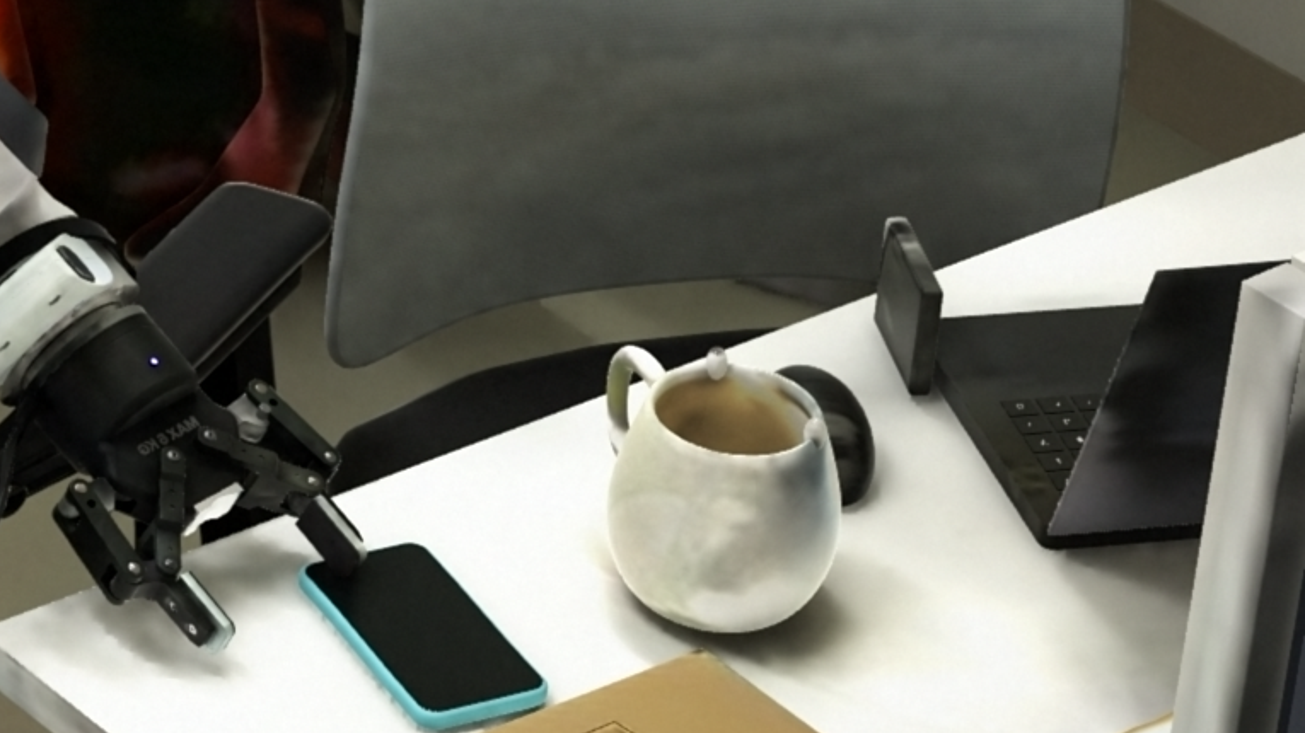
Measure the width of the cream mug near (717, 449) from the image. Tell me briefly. About 0.11 m, judging by the image.
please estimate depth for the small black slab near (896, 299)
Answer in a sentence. Its depth is about 3.27 m.
